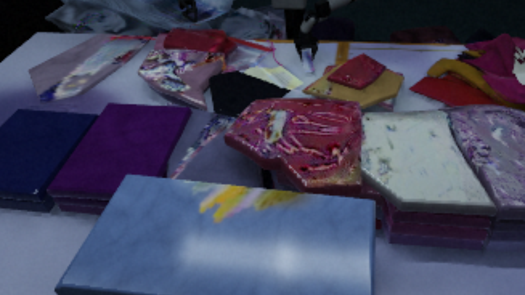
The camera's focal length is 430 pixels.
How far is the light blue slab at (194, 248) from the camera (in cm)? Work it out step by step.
Real size ≈ 66.1 cm
Endpoints: (86, 236), (375, 268)
Size in the image = √((375 - 86)² + (268 - 236)²) = 291 px
Depth = focal length × real size / size in the image = 430 × 66.1 / 291 = 97.7 cm
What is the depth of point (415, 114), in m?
1.395
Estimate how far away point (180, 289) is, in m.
0.891
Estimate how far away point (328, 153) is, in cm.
124.2
